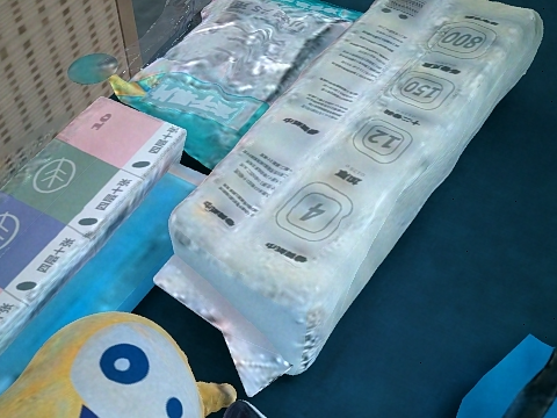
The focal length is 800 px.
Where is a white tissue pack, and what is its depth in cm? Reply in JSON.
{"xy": [259, 264], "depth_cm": 45.2}
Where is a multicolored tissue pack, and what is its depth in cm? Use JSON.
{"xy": [123, 143], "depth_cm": 56.0}
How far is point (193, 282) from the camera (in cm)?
47.6
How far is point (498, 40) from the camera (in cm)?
55.3
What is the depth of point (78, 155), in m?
0.555
